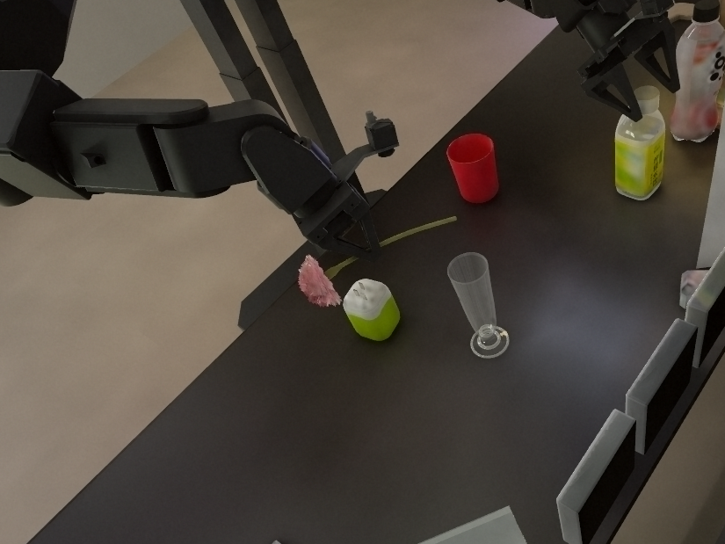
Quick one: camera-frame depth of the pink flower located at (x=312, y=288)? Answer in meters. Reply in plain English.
About 0.644 m from the camera.
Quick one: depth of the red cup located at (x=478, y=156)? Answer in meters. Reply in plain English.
About 0.979 m from the camera.
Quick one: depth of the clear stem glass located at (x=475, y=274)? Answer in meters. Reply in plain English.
About 0.736 m from the camera.
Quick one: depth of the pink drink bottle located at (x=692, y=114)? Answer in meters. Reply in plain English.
About 0.907 m from the camera.
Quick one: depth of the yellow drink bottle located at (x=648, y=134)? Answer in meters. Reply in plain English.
About 0.809 m from the camera.
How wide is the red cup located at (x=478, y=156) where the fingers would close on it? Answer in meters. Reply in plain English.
I'd say 0.065 m.
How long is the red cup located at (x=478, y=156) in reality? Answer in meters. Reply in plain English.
Maybe 0.108 m.
